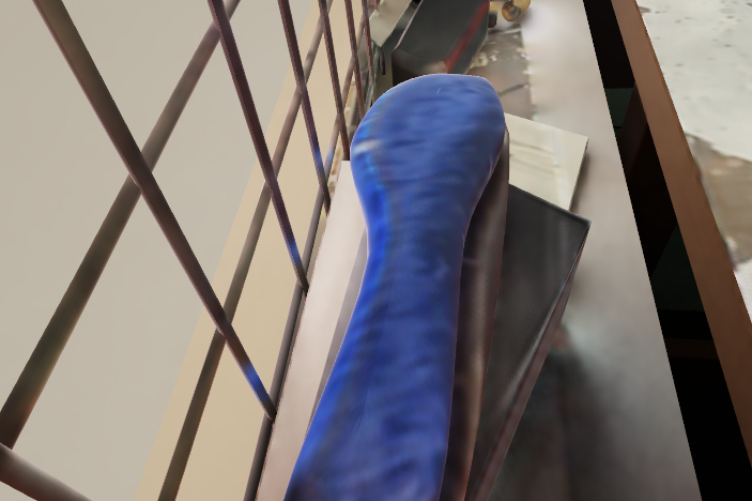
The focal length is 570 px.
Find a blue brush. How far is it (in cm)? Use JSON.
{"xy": [432, 260], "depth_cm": 15.7}
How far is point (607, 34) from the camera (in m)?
1.650
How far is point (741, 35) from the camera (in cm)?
30.0
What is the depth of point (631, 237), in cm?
30.6
